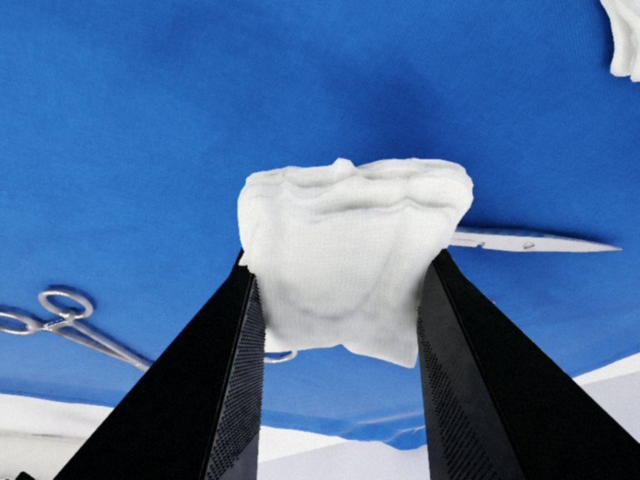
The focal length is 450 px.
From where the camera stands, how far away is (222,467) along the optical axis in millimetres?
72

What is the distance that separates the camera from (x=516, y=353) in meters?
0.08

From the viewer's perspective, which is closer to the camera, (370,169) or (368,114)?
(370,169)

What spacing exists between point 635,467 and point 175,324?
25.8 centimetres

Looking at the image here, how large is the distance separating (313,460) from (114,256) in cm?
46.1

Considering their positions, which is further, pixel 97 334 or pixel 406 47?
pixel 97 334

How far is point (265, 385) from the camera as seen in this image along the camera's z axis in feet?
1.20

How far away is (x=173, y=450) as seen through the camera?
6.4 centimetres

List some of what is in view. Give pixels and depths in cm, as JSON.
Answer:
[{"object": "silver scissors", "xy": [522, 237], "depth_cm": 20.1}, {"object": "silver clamp", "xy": [140, 364], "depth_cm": 31.6}]

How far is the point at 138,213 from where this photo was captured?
0.20 meters

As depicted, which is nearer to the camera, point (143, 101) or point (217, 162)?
point (143, 101)

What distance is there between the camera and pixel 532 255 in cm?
22.5

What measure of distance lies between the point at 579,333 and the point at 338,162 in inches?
10.94

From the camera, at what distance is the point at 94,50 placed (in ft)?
0.45

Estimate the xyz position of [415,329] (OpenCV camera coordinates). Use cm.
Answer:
(2.5, 2.4, 11.9)

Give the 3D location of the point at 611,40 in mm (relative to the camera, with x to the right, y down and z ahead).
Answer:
(89, -61, 137)

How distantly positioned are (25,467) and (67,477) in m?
0.52

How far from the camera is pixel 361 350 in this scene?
128 mm
